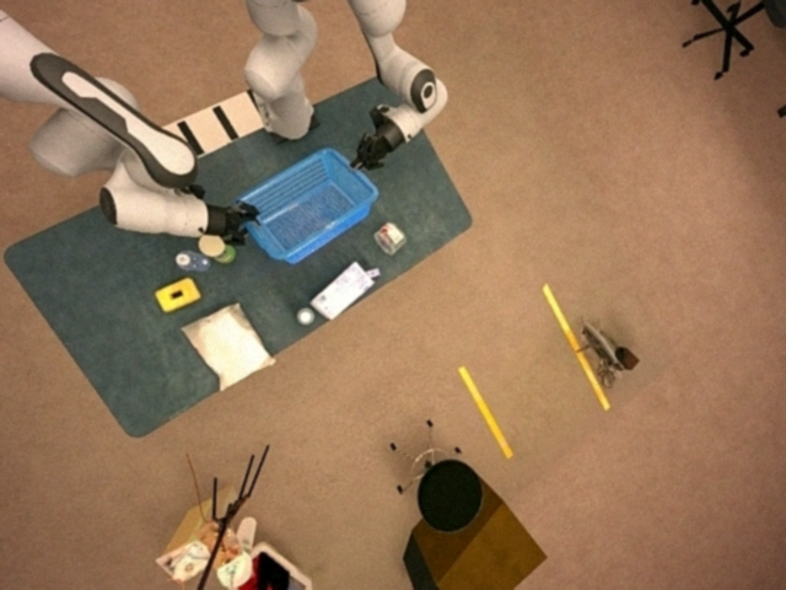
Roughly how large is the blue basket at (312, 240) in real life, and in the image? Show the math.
Real span ≈ 35.1 cm
Opposite edges: (254, 238), (358, 169)
Span in pixels = sqrt((358 - 254)^2 + (238 - 169)^2) = 125 px
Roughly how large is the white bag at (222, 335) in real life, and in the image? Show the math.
Real span ≈ 23.2 cm
Opposite edges: (210, 315), (247, 374)
Span in pixels = sqrt((247 - 210)^2 + (374 - 315)^2) = 70 px
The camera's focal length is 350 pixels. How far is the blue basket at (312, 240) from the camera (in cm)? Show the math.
Depth = focal length * real span / span in pixels = 350 * 35.1 / 125 = 98.3 cm
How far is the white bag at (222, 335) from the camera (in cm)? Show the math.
Depth = focal length * real span / span in pixels = 350 * 23.2 / 70 = 116.0 cm
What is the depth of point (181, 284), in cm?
112.1
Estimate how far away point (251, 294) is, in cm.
119.3
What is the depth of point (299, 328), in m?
1.225
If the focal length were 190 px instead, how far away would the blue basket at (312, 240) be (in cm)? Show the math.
Depth = focal length * real span / span in pixels = 190 * 35.1 / 125 = 53.4 cm
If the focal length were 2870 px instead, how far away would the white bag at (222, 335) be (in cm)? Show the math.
Depth = focal length * real span / span in pixels = 2870 * 23.2 / 70 = 951.2 cm
